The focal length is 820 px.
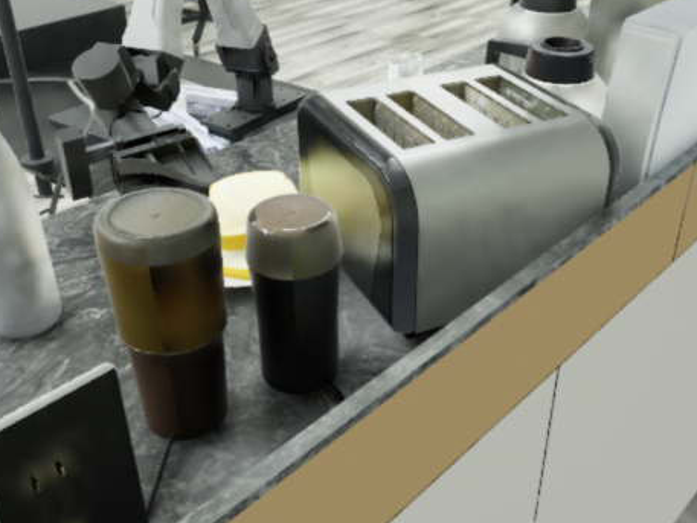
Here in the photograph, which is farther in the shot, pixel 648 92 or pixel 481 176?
pixel 648 92

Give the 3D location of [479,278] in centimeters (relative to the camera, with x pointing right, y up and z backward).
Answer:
(13.1, -1.7, -81.7)

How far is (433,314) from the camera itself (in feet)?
2.675

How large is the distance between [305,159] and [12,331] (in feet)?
1.142

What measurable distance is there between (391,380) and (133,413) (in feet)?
0.859

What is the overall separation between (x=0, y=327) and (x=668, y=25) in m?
0.748

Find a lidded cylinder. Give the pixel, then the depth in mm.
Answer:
[305,316], 715 mm

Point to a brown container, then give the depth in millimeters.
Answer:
(150, 301), 626 millimeters

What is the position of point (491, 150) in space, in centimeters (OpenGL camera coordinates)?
(13.8, 10.7, -78.2)

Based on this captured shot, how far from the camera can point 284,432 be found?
72.6cm

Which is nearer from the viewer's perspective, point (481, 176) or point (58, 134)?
point (481, 176)

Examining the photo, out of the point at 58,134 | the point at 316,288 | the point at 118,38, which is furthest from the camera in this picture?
the point at 118,38

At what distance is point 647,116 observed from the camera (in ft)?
2.848

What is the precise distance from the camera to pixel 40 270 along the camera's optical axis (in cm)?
81.8

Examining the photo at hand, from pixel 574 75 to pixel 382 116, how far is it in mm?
347

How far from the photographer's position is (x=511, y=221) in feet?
2.618

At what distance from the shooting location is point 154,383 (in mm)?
681

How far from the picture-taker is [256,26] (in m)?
1.328

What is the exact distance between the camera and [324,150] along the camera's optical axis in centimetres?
86.7
